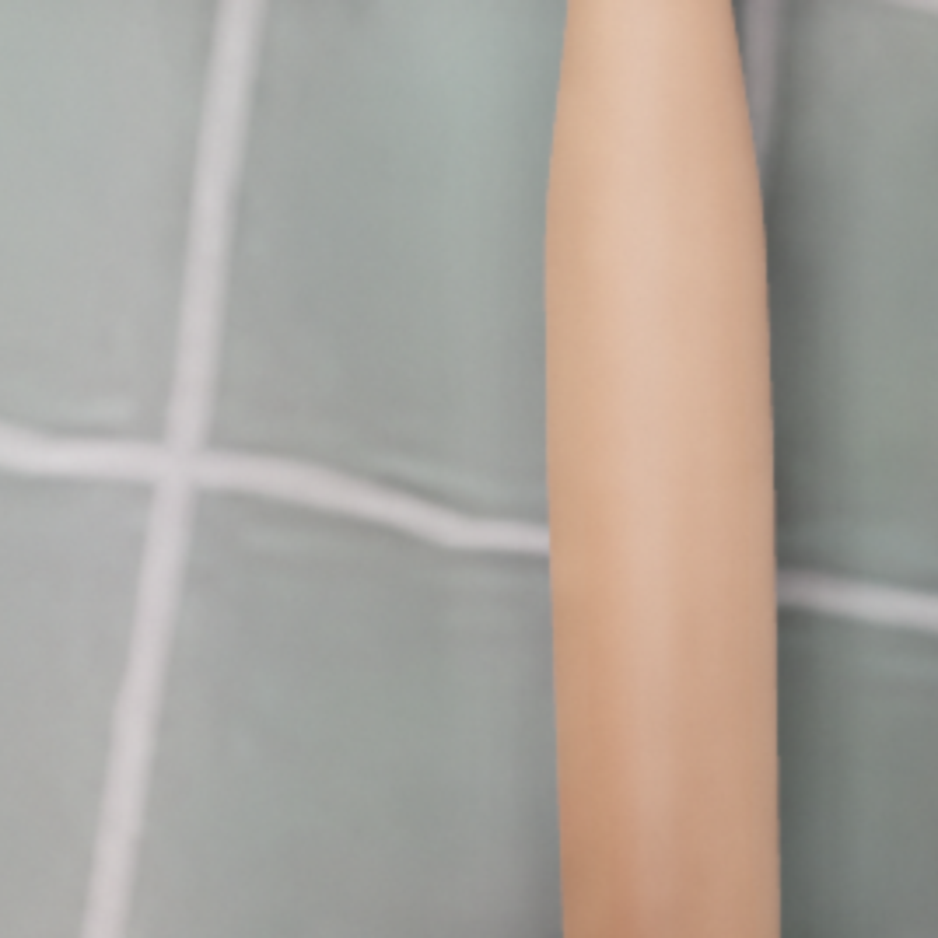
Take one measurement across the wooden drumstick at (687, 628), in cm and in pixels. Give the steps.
Real size ~ 1.5 cm
Edge pixels: (553, 632), (776, 627)
Size in pixels = sqrt((776 - 553)**2 + (632 - 627)**2) = 223 px
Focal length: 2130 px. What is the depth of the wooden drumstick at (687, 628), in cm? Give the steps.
Depth = focal length * real size / size in pixels = 2130 * 1.5 / 223 = 14.3 cm
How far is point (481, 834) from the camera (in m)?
0.174
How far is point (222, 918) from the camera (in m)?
0.174
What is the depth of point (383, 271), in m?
0.166
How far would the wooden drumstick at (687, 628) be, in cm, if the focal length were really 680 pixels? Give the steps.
Depth = focal length * real size / size in pixels = 680 * 1.5 / 223 = 4.6 cm
